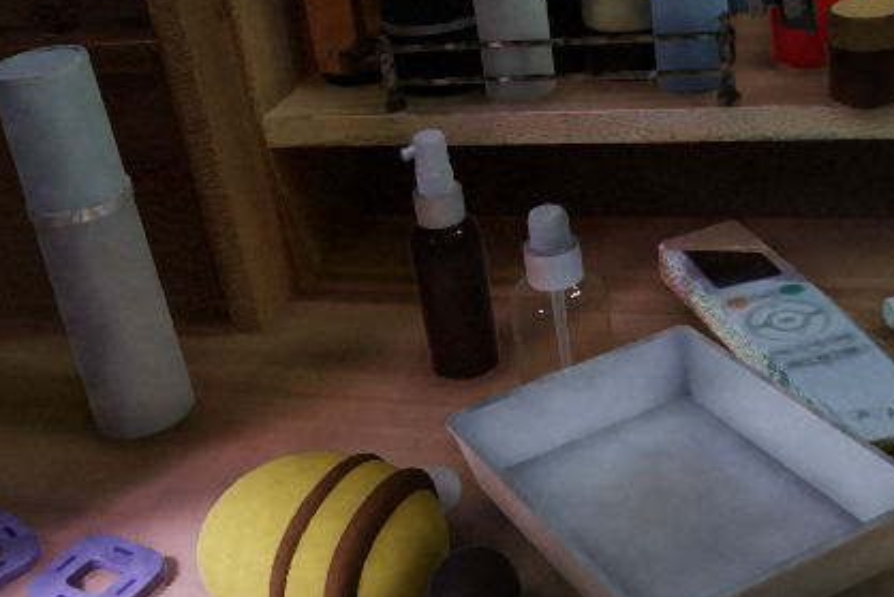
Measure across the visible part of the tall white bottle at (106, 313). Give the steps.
Real span ~ 4.5 cm
Edges: (64, 326), (164, 297)
Apparent span = sqrt((164 - 64)**2 + (326 - 297)**2) = 104 px
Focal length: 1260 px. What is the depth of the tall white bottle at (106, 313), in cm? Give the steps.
Depth = focal length * real span / apparent span = 1260 * 4.5 / 104 = 54.5 cm
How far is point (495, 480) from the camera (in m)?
0.472
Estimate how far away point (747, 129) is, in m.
0.559
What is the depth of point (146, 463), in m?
0.562
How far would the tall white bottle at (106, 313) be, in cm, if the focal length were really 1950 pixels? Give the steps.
Depth = focal length * real span / apparent span = 1950 * 4.5 / 104 = 84.4 cm
